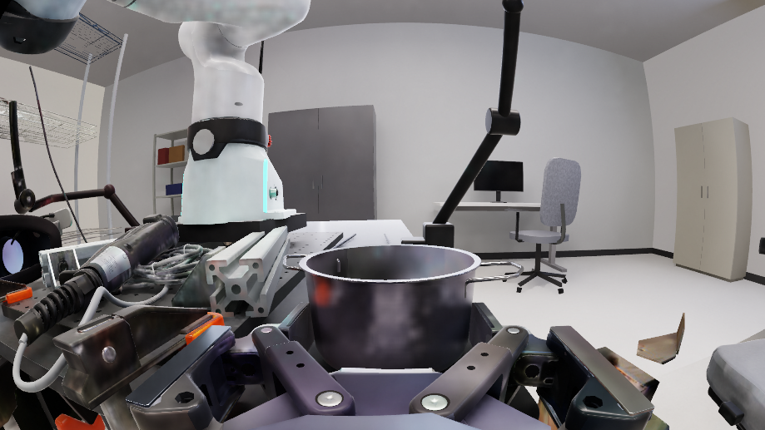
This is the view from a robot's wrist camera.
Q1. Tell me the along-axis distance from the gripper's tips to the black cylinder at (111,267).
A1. 23 millimeters

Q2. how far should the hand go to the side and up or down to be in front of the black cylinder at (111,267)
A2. 242 millimeters to the left, 13 millimeters up

